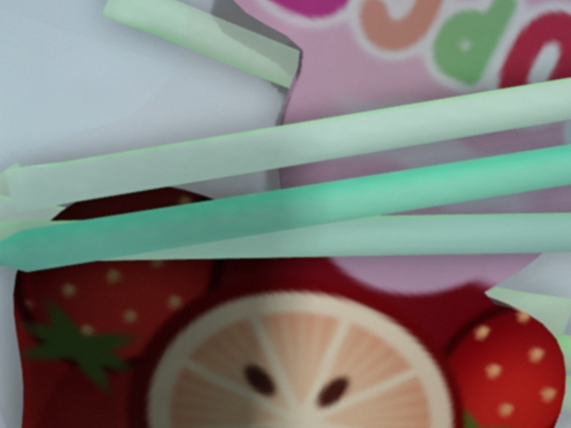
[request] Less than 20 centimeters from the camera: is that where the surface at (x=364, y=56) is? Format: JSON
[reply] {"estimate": true}
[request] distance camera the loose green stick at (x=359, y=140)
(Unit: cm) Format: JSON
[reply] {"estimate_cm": 9.2}
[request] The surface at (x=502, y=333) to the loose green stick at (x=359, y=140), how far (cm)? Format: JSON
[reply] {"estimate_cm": 2.9}
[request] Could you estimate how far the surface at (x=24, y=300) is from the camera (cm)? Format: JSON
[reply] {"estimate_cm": 10.0}
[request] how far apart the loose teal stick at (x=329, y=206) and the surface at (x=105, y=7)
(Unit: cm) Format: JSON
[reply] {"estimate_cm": 3.1}
